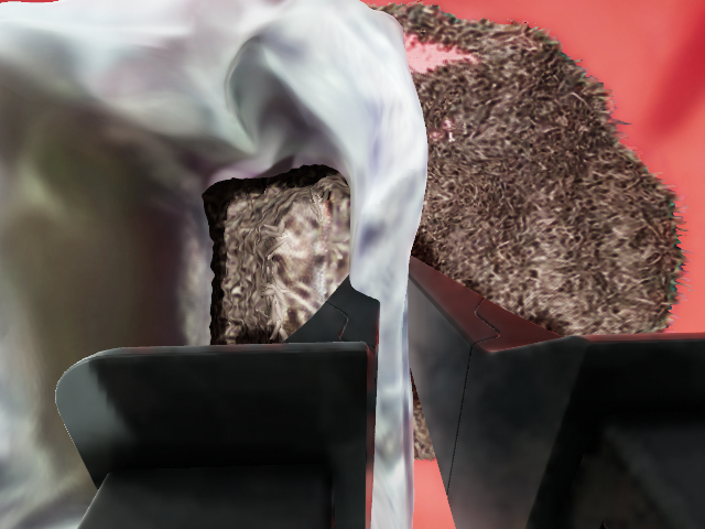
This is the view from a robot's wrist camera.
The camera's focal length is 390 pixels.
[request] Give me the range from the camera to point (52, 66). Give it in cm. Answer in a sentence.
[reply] The camera sees point (52, 66) at a depth of 8.7 cm.
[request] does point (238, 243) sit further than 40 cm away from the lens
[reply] no
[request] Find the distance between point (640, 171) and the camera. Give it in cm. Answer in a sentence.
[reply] From the look of it, point (640, 171) is 37.6 cm from the camera.
